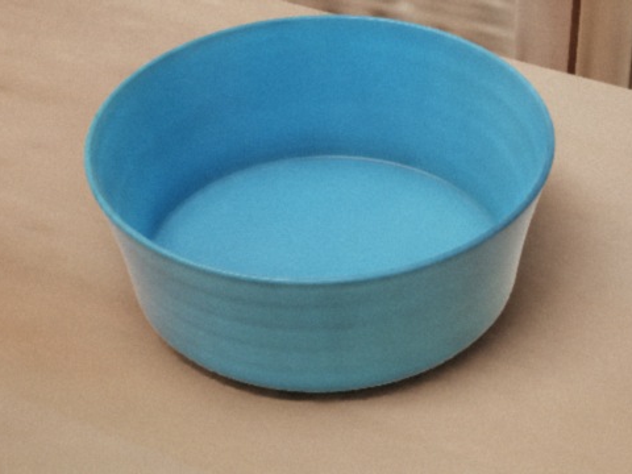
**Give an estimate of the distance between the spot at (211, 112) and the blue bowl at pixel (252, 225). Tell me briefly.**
34 mm

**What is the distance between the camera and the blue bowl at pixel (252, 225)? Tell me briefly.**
463 mm.

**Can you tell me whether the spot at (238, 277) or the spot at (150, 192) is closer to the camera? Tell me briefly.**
The spot at (238, 277), it seems.

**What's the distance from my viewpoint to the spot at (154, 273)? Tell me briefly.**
Maybe 401 mm.

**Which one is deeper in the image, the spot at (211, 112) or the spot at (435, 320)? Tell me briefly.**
Probably the spot at (211, 112).

